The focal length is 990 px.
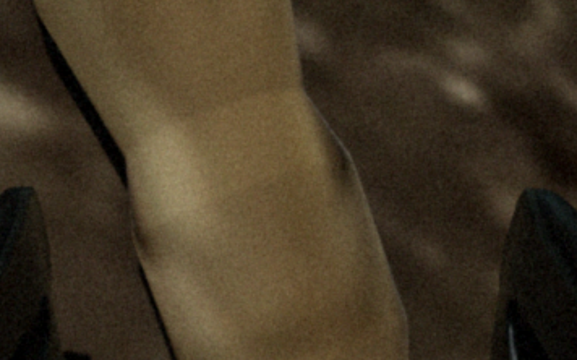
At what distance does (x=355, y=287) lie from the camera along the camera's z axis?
0.422ft

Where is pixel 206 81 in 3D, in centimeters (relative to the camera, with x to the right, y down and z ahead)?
(-1.1, -1.3, 12.8)

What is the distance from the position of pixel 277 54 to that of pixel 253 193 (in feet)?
0.069

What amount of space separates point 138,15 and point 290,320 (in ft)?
0.144

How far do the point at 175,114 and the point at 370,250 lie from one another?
3.2 cm

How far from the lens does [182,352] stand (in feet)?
0.436

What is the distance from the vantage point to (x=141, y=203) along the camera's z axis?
132 millimetres

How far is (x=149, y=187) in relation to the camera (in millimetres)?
130

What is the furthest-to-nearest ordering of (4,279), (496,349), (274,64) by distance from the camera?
1. (274,64)
2. (496,349)
3. (4,279)

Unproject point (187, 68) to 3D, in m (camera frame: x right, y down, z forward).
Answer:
(-0.013, -0.014, 0.128)

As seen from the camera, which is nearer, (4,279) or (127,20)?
(4,279)

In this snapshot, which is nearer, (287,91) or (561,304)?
(561,304)

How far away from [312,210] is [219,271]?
0.014m

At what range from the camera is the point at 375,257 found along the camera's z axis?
5.26 inches

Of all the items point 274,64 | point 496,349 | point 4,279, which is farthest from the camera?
point 274,64

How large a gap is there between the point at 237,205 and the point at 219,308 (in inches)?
0.53

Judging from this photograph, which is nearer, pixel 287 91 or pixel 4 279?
pixel 4 279

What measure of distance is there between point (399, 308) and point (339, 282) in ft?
0.042

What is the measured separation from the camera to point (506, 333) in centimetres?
10.7

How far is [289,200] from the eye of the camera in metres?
0.126

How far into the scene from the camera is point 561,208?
10.5 centimetres

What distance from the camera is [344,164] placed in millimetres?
135

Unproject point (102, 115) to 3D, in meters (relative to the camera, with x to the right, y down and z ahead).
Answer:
(-0.026, -0.009, 0.138)
